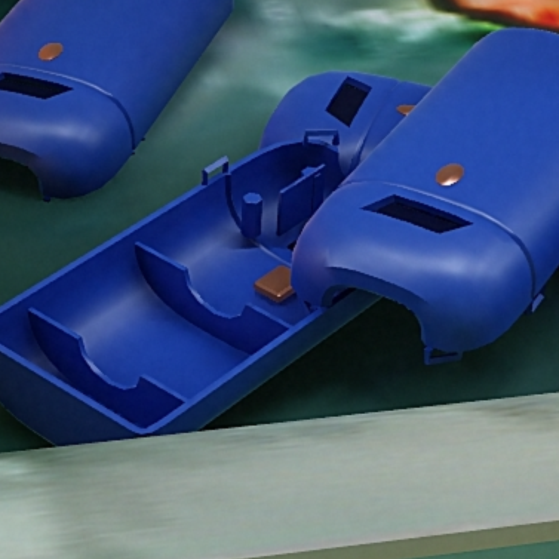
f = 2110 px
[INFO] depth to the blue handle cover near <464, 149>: 0.394 metres
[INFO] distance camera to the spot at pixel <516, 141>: 0.398 metres
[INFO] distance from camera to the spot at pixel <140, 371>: 0.384 metres
